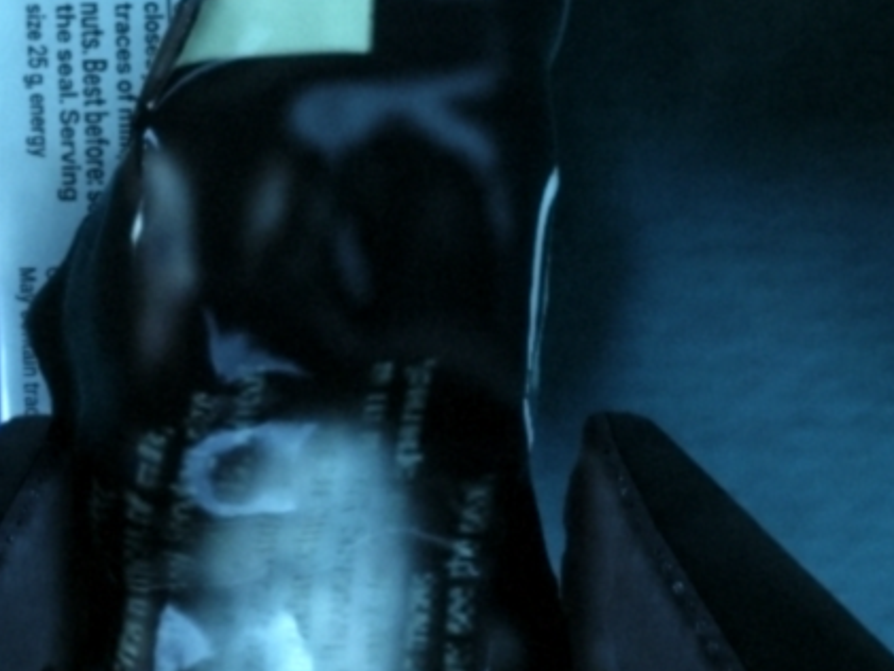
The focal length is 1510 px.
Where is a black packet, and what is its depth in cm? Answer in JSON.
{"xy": [234, 291], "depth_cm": 7.7}
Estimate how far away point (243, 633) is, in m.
0.08
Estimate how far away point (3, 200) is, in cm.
11.7
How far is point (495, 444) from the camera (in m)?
0.08
